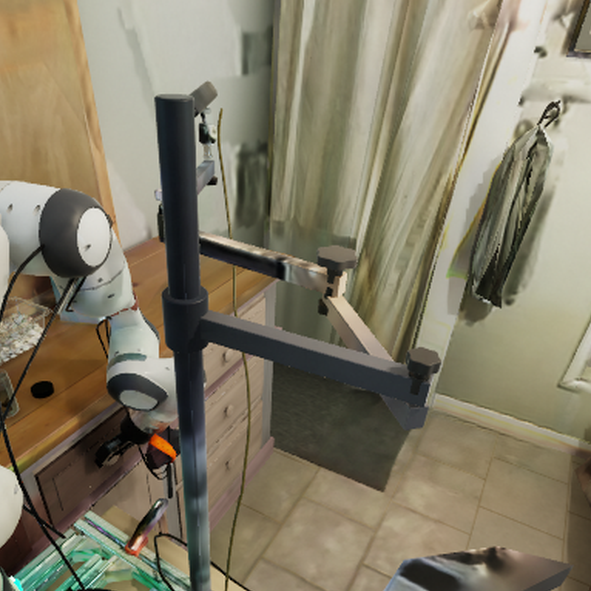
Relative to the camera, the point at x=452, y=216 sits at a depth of 2.15 m.
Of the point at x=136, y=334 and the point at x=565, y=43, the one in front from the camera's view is the point at x=136, y=334.
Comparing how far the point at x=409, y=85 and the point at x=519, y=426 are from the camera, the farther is the point at x=519, y=426.
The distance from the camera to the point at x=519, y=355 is 2.25 m.
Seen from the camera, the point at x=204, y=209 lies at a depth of 2.06 m.
